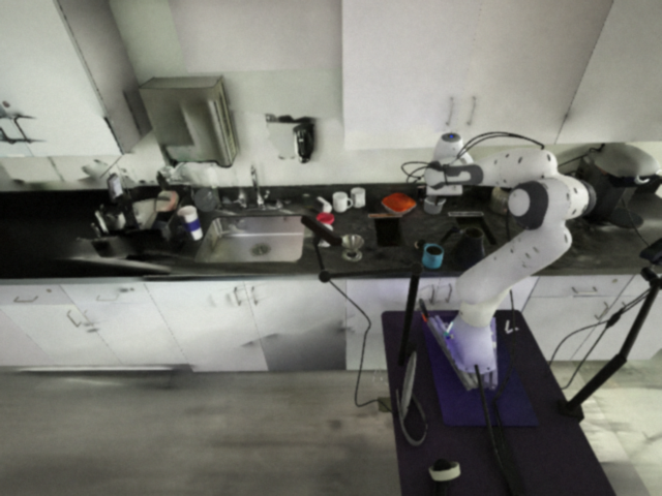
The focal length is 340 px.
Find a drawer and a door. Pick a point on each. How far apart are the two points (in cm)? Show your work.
Drawer: at (544, 287), depth ≈ 159.3 cm
Door: at (305, 313), depth ≈ 173.4 cm
Offset across the image ≈ 114.2 cm
Depth offset = 173.4 - 159.3 = 14.1 cm
Straight-line distance = √(offset across the image² + depth offset²) = √(114.2² + 14.1²) = 115.1 cm
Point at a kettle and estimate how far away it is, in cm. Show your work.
Location: (470, 256)
Edge pixels: (462, 229), (462, 267)
Apparent size = 267 - 229 = 38 px
Actual size ≈ 17.0 cm
Distance from the camera = focal length × actual size / apparent size = 340 × 17.0 / 38 = 152.1 cm
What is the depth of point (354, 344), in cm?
190.8
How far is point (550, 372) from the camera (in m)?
1.257
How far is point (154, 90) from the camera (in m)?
1.427
